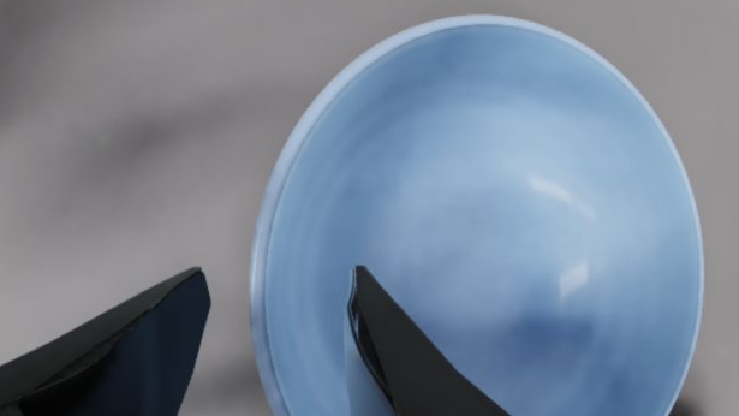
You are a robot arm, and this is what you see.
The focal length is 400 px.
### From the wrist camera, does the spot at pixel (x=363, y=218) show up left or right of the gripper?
Right.

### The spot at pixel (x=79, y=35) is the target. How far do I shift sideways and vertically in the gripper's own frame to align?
Left: 3.6 inches and up: 2.6 inches.

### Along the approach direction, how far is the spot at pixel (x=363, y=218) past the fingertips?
Approx. 1.7 inches.

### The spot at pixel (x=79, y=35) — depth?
Approx. 4.3 inches.

